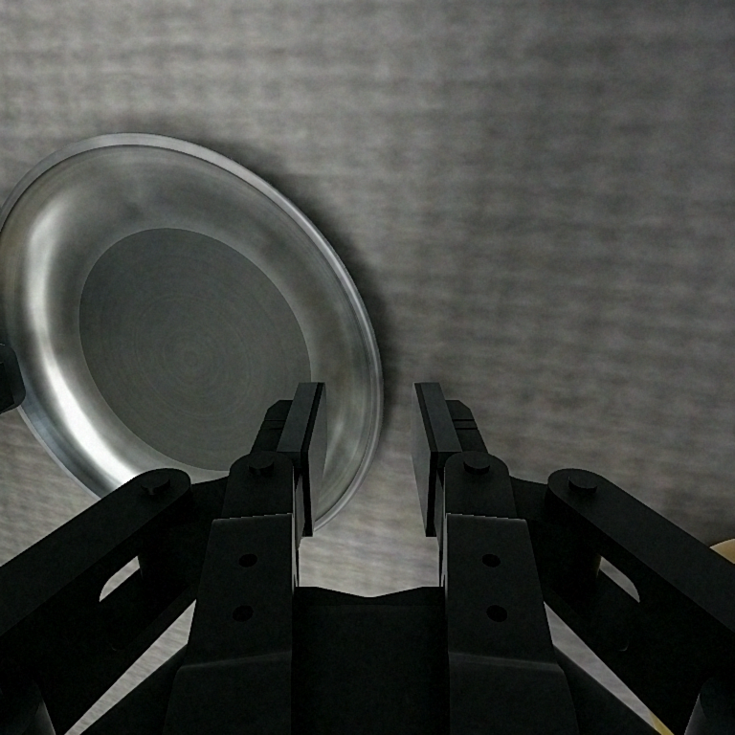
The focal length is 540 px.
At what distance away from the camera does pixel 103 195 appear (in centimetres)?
16.2

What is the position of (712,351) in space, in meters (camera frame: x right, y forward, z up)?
(0.087, 0.137, 0.004)

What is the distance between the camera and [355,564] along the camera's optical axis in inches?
7.77

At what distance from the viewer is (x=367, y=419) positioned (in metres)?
0.159

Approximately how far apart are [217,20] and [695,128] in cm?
11.8

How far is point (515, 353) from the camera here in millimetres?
151

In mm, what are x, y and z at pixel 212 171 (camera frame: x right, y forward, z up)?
(-41, 144, 52)

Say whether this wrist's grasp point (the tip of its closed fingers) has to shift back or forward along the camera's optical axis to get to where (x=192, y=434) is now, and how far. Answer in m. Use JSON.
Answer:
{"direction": "forward", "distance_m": 0.050}

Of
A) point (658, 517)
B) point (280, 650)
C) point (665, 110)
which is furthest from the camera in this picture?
point (665, 110)

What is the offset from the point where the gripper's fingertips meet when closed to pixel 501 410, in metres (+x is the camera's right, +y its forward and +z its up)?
(0.039, 0.016, 0.003)

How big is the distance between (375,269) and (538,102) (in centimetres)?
5.7

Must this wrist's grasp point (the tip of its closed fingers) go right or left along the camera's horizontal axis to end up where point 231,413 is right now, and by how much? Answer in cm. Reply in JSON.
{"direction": "left", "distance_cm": 4.7}

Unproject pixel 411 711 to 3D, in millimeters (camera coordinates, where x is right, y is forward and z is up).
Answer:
(5, 61, -39)

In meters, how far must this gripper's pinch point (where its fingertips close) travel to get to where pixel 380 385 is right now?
0.013

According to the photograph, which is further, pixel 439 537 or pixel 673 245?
pixel 673 245

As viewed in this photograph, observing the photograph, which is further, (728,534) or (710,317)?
(728,534)

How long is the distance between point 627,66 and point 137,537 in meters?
0.137

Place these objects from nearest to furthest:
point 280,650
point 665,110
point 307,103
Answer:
point 280,650 < point 665,110 < point 307,103

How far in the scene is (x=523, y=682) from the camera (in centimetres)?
5.5

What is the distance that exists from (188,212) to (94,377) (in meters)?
0.076

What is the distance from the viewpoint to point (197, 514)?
99 mm

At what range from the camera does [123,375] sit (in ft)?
0.626

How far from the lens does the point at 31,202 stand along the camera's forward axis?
6.36 inches

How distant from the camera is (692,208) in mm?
126

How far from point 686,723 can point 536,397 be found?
3.43 inches

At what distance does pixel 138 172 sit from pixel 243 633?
135 millimetres

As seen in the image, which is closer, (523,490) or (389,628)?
(389,628)
